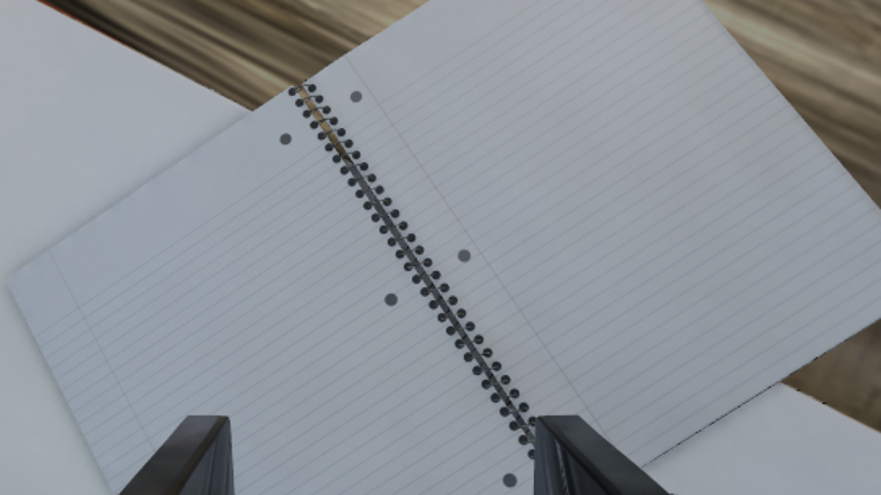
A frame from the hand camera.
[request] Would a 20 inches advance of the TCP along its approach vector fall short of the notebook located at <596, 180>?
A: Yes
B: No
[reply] B
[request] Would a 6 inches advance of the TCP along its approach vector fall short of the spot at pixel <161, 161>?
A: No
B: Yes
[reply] B
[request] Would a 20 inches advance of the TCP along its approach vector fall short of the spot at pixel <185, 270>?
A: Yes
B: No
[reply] B
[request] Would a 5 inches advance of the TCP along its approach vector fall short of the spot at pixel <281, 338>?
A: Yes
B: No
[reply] A
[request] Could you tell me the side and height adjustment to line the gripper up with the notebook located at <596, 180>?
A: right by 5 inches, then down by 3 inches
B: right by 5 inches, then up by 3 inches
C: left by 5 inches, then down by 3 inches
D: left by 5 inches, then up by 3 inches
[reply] B
